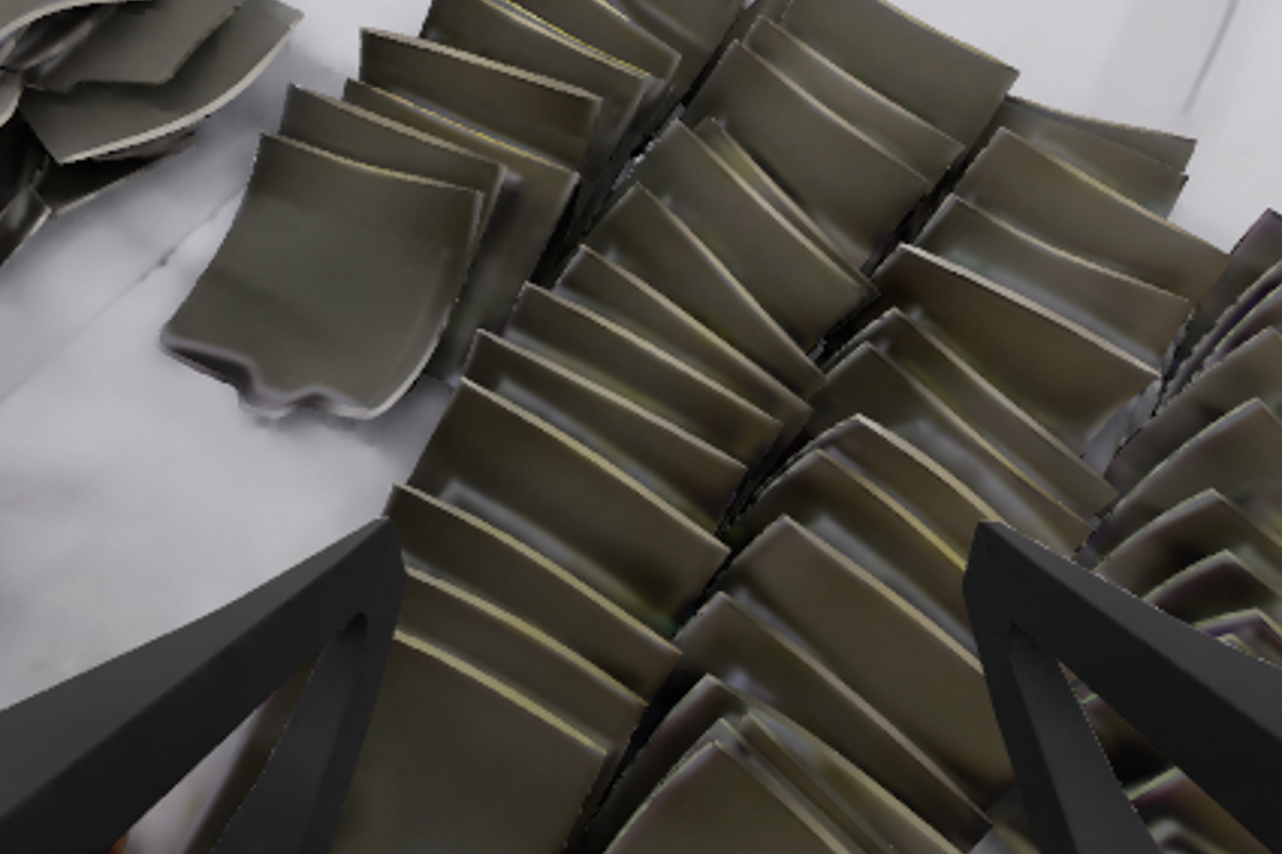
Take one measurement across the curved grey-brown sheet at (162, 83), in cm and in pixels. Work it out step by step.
True size ≈ 13.6 cm
Opposite edges: (36, 133), (295, 31)
Apparent size = √((295 - 36)² + (133 - 31)²) = 278 px
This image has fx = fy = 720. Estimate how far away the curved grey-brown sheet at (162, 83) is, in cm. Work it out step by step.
Distance = focal length · true size / apparent size = 720 · 13.6 / 278 = 35.2 cm
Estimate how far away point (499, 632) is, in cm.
28.5
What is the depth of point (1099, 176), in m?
0.40
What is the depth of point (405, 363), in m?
0.34
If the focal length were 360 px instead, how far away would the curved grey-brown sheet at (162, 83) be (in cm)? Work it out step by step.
Distance = focal length · true size / apparent size = 360 · 13.6 / 278 = 17.6 cm
